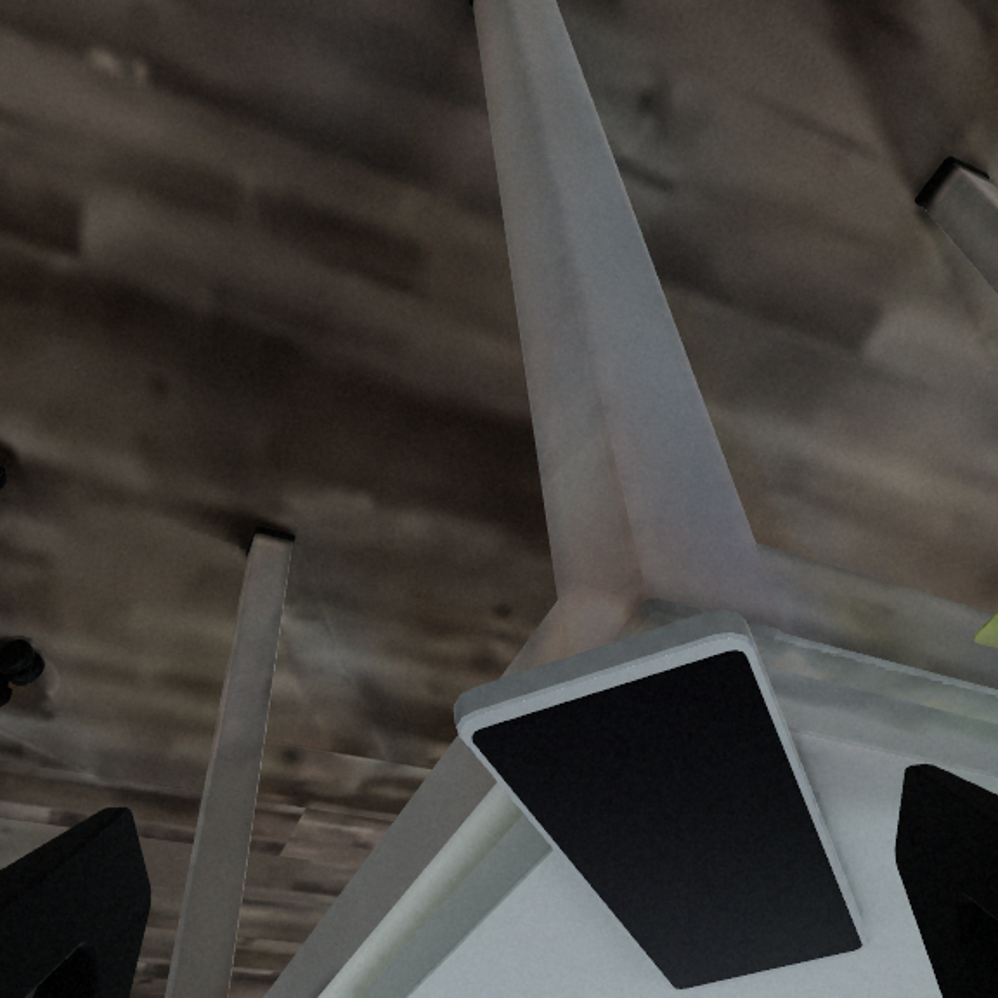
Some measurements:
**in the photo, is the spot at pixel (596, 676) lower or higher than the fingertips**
Higher.

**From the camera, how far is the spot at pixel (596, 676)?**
Roughly 23.1 cm.

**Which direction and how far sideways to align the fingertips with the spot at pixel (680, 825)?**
5.3 cm to the right.

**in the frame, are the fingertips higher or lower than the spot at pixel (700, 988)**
Higher.

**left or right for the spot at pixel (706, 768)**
Right.

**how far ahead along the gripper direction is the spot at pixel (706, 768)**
Roughly 12.4 cm.

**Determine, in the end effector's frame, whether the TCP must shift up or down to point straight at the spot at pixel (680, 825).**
Down.

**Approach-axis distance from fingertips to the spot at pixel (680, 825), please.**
Roughly 13.5 cm.

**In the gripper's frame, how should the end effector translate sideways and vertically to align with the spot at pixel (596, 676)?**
2.3 cm to the right; 4.9 cm down.

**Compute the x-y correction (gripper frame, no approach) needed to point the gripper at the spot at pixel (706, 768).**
5.6 cm to the right; 8.9 cm down.

